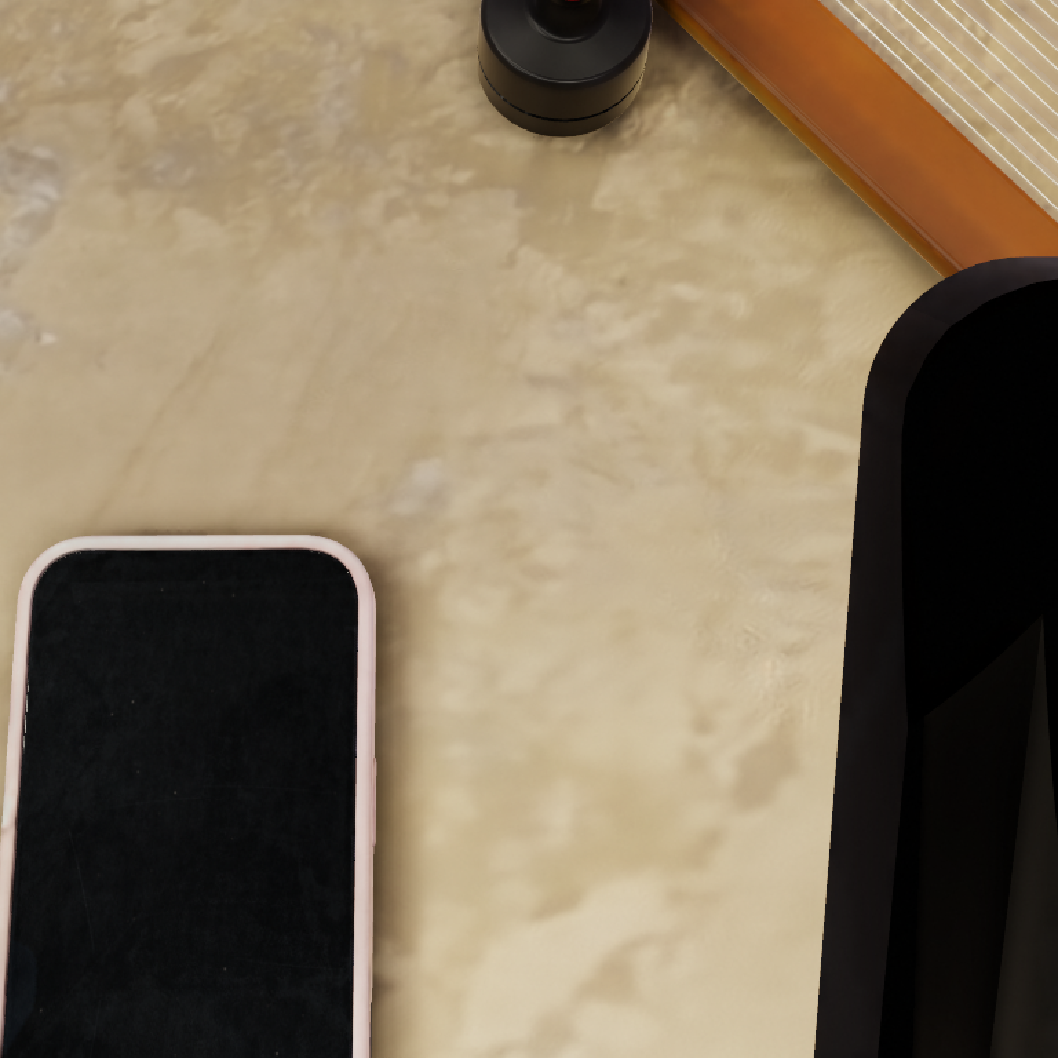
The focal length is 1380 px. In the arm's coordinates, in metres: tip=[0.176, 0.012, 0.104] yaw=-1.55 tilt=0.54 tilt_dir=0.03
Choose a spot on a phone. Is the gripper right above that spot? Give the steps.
Phone: pixel (112, 929)
Going straight down, the gripper lands at: (438, 776)
Error right in the image ≈ -0.065 m
Error up in the image ≈ -0.032 m
Image right, in the arm's axes = (cos(yaw), sin(yaw)) = (cos(-1.55), sin(-1.55)) = (0.021, -1.000)
Image up, in the arm's axes = (-sin(yaw), cos(yaw)) = (1.000, 0.021)
Move = error right × image right + error up × image up = -0.065 × (0.021, -1.000) + (-0.032) × (1.000, 0.021) = (-0.033, 0.064) m
Target = tip + move = (0.176, 0.012) + (-0.033, 0.064) = (0.143, 0.076) m
Distance to move = √((-0.033)² + 0.064²) = 0.072 m
Lined up (within 0.02 m)? 0.072 ≥ 0.02, so no
